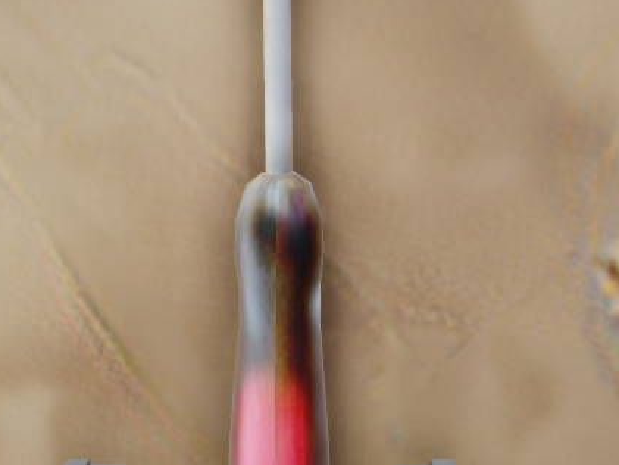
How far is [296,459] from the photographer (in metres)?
0.176

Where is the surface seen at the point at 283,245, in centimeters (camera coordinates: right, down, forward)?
(-0.5, 0.2, 17.2)

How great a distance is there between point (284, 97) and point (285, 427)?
6.3 cm

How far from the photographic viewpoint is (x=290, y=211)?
173 millimetres

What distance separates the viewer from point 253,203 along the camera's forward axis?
0.175 metres

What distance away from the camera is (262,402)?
0.175m

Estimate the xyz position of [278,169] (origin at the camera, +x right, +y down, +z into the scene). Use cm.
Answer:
(-0.6, -1.2, 18.0)

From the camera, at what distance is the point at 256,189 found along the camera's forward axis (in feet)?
0.575

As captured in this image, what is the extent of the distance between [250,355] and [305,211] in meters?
0.029

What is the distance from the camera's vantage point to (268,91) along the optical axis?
17.8 centimetres

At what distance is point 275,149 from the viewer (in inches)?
7.05

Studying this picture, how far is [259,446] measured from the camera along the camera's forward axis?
17.5 centimetres

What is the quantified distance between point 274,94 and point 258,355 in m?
0.050

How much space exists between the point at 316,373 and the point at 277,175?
0.039m

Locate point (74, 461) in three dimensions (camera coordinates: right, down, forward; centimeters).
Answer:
(-4.8, 4.7, 18.6)

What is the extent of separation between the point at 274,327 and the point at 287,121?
3.9cm

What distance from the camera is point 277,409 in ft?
0.574
